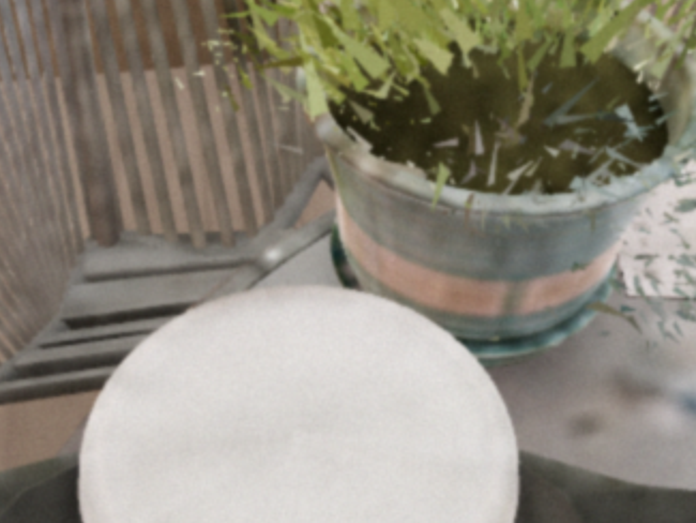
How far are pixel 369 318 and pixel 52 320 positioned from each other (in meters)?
0.712

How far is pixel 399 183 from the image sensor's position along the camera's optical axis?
0.323 metres

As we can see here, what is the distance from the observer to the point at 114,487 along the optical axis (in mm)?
81

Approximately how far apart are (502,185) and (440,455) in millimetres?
276

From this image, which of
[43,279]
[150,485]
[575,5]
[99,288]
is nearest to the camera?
[150,485]

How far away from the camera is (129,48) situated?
30.10 inches

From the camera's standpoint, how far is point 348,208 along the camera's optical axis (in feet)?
1.249

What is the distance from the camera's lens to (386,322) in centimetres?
9.6

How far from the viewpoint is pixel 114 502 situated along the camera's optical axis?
8.0 cm

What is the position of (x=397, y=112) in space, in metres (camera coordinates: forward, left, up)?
(0.383, -0.020, 0.059)

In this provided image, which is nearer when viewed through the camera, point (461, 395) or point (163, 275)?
point (461, 395)

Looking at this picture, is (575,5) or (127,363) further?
(575,5)

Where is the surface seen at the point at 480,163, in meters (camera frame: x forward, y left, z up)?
(0.361, -0.050, 0.037)

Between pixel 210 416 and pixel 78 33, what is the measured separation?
70.4cm

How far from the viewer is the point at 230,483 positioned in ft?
0.269

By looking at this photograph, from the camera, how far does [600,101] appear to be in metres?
0.390

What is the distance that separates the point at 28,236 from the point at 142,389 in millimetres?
664
